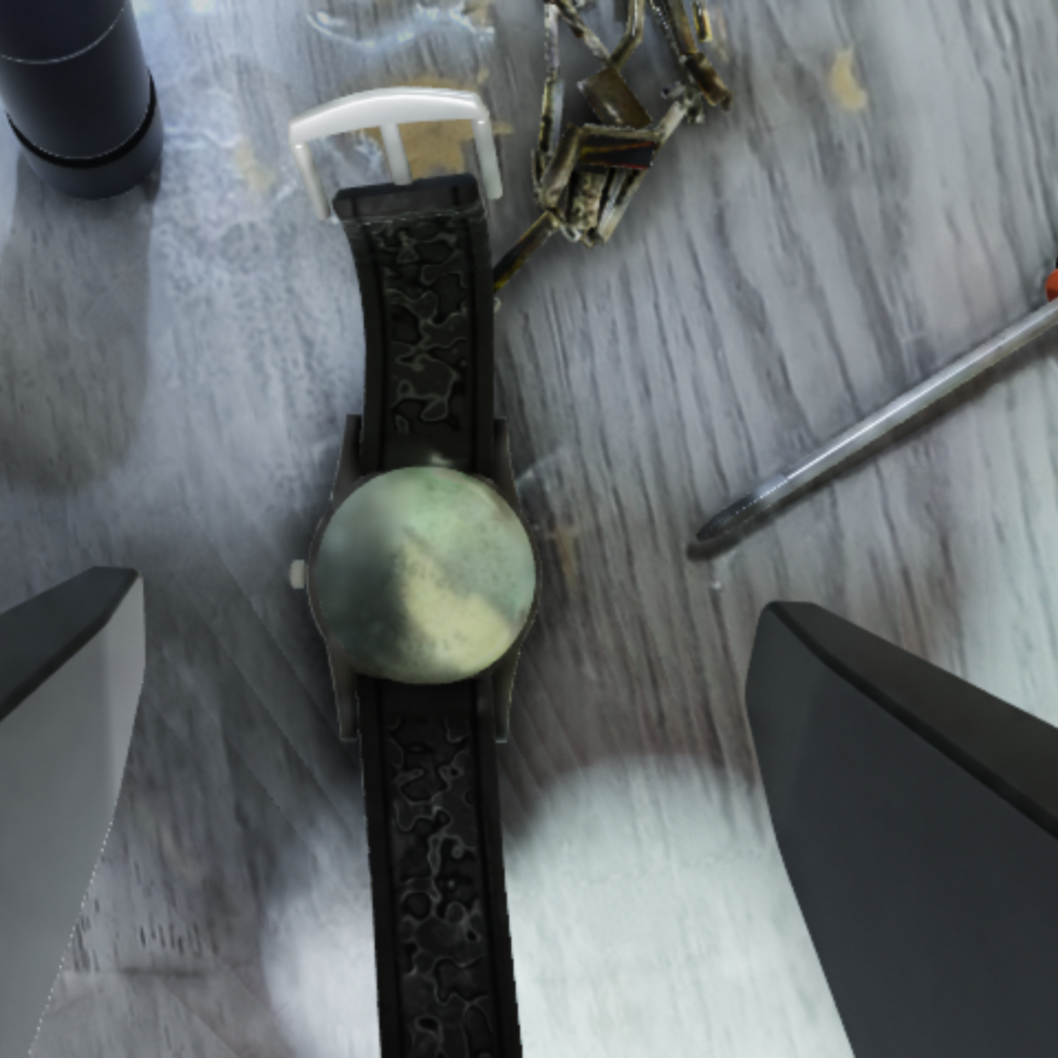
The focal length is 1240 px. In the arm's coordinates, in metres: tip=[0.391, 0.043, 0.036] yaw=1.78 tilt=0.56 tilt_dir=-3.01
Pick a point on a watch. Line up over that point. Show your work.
Watch: at (397, 607)
Spot straight below the gripper: (369, 662)
Offset right in the picture ≈ 0.005 m
Offset up in the picture ≈ 0.009 m
Picture right, in the arm's axes = (cos(yaw), sin(yaw)) = (cos(1.78), sin(1.78)) = (-0.208, 0.978)
Picture up, in the arm's axes = (-sin(yaw), cos(yaw)) = (-0.978, -0.208)
Move = offset right × picture right + offset up × picture up = 0.005 × (-0.208, 0.978) + 0.009 × (-0.978, -0.208) = (-0.010, 0.003) m
Target = tip + move = (0.391, 0.043) + (-0.010, 0.003) = (0.381, 0.046) m
Distance to move = √((-0.010)² + 0.003²) = 0.010 m
Lined up before moving (within 0.02 m)? 0.010 < 0.02, so yes
